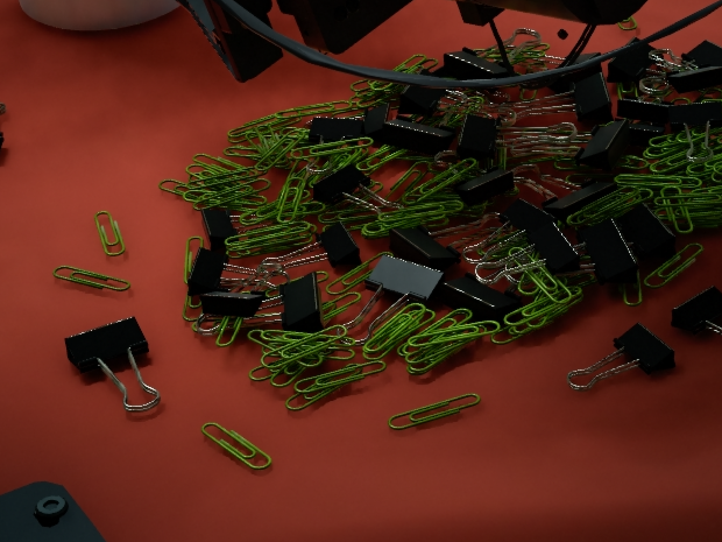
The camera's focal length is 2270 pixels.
1. the green paper clip located at (308, 339) further than 100 centimetres from cam
Reply YES or NO.
NO.
2. the black binder clip located at (595, 88) further than 40 centimetres from cam
Reply YES or NO.
YES.
3. pixel (283, 291) further than 160 centimetres from cam
Reply YES or NO.
NO.
4. pixel (281, 22) further than 50 centimetres from cam
Reply YES or NO.
YES.
